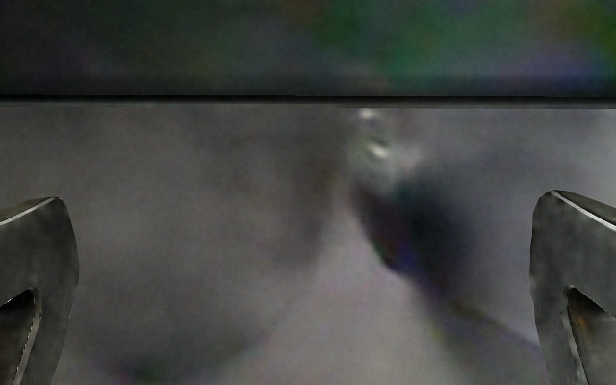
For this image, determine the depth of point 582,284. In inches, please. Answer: Roughly 3.0 inches
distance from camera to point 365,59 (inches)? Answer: Roughly 2.6 inches
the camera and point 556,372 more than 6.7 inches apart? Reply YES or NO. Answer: NO
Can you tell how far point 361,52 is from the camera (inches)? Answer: Roughly 2.6 inches
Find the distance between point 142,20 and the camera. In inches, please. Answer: Roughly 2.6 inches
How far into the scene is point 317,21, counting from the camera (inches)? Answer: Roughly 2.6 inches
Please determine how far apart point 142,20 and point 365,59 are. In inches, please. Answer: Roughly 0.9 inches
